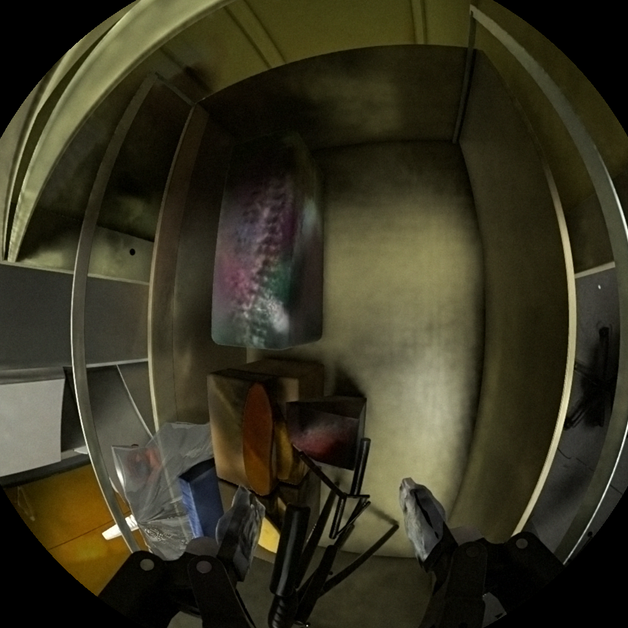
viewer distance to the dark patterned case located at (252, 231):
21.0 centimetres.
distance from camera to the dark angular container located at (335, 443):
19.8 centimetres.
the small black tripod located at (290, 568) depth value:
9.8 centimetres.
